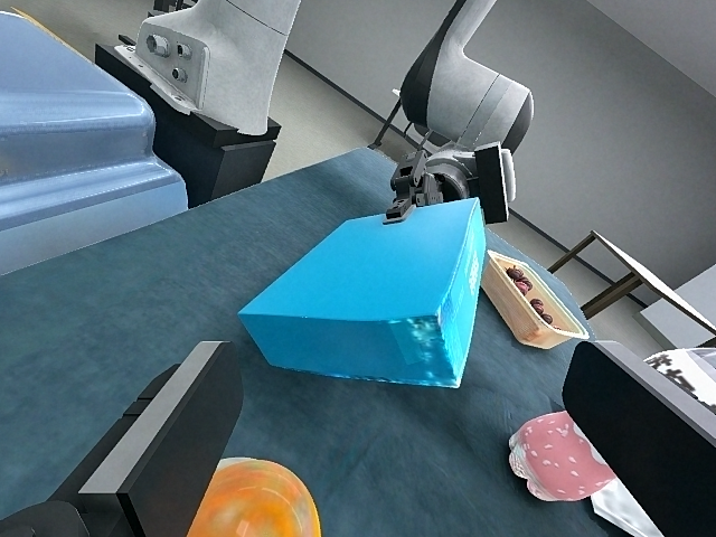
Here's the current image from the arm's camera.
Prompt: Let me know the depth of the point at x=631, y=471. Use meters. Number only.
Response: 0.061

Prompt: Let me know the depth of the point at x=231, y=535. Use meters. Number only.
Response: 0.117

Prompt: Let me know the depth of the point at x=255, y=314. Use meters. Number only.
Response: 0.195

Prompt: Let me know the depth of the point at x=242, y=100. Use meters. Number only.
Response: 0.439

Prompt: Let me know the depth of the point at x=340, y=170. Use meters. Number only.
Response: 0.629

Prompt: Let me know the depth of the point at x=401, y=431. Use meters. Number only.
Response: 0.254

